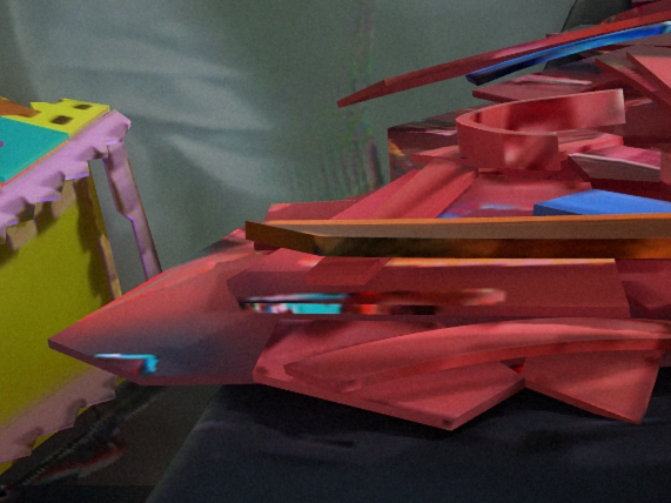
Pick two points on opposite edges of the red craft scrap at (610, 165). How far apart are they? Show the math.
Actual span ≈ 2.0 cm
Opposite edges: (567, 163), (660, 169)
Span in pixels = √((660 − 567)² + (169 − 163)²) = 93 px
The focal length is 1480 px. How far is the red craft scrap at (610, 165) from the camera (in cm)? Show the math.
Depth = focal length × actual span ÷ span in pixels = 1480 × 2.0 ÷ 93 = 31.8 cm
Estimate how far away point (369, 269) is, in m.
0.29
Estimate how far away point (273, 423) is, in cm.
28.5
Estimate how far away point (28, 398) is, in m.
0.79
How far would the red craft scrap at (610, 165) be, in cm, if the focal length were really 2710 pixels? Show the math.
Depth = focal length × actual span ÷ span in pixels = 2710 × 2.0 ÷ 93 = 58.3 cm
